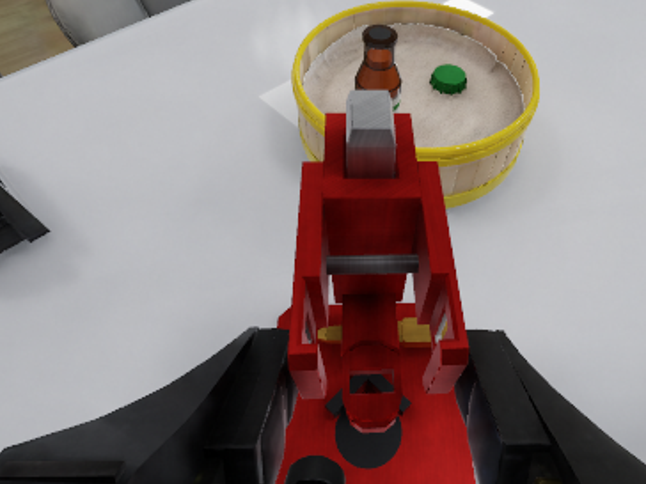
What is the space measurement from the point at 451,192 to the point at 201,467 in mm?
291

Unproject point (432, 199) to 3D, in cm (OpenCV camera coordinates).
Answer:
(3.3, -1.3, 11.8)

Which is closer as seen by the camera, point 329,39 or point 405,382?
point 405,382

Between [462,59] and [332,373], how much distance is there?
334 mm

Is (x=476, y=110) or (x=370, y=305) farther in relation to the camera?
(x=476, y=110)

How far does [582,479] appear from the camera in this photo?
62mm

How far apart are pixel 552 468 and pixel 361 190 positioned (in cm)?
8.3

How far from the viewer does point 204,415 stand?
79 mm

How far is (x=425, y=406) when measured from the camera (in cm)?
24.5

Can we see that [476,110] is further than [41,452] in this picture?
Yes

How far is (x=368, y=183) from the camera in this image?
12.3 cm

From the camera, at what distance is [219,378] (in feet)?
0.285

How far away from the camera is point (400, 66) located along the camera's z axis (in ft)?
1.330

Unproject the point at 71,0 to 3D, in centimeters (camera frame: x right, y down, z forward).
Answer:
(-28.5, -28.4, 54.9)

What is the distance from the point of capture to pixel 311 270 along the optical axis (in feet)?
0.353

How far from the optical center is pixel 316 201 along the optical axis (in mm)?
120

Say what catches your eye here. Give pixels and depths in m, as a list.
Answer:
- yellow rimmed basket (465, 181): 0.319 m
- grey metallic bar (375, 139): 0.114 m

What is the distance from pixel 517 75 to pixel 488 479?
0.385 meters
